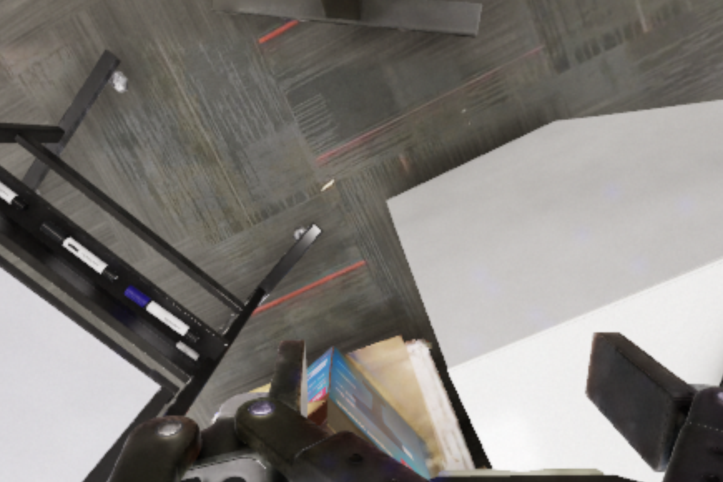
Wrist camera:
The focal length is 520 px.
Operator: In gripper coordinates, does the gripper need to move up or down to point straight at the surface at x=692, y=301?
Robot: Down
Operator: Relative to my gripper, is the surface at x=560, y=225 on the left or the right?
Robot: Right
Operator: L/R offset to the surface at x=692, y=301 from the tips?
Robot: Right by 189 mm
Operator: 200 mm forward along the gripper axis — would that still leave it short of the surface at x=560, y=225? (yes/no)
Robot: Yes
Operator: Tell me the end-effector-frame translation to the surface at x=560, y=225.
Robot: Right by 191 mm, down by 32 mm and forward by 357 mm
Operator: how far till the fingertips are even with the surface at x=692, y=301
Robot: 152 mm
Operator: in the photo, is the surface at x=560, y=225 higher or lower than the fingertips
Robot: Higher
